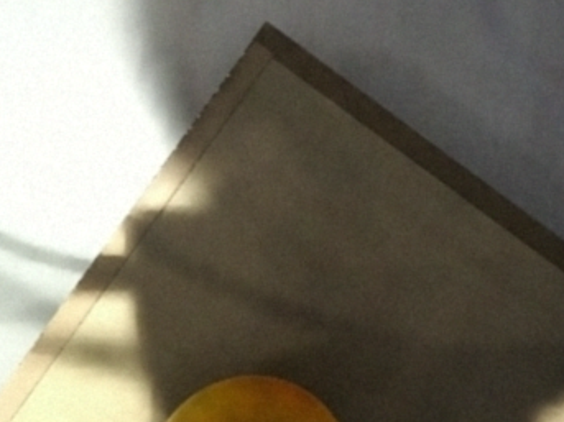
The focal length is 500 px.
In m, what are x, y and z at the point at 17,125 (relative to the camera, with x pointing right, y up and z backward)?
(-0.117, 0.037, -0.208)

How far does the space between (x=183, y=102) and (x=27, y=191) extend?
0.260 feet

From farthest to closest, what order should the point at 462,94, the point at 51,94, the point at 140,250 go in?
1. the point at 462,94
2. the point at 51,94
3. the point at 140,250

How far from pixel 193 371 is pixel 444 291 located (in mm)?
89

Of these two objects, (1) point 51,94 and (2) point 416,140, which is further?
(1) point 51,94

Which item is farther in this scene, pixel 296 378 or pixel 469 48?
pixel 469 48

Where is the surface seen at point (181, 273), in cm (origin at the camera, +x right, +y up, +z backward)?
(-3.4, -2.1, -16.2)

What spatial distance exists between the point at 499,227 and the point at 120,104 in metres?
0.157

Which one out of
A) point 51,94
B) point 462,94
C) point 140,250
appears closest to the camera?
point 140,250

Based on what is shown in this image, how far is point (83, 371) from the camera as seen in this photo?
0.519ft

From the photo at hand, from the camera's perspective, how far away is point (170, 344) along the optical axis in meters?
0.162

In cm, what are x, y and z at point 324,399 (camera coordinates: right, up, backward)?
(1.4, -6.4, -16.7)

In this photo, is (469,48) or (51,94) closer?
(51,94)

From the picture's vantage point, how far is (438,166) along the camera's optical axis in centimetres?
17.2

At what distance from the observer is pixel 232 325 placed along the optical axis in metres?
0.164

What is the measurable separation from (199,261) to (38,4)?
0.141 metres

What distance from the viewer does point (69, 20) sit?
0.694 ft

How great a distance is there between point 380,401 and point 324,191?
0.242 ft

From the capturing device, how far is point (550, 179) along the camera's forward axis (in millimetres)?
234

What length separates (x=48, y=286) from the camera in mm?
208

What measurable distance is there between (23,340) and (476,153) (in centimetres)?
21.7

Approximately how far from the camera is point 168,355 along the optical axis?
161 mm

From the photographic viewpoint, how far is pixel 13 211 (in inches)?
8.16
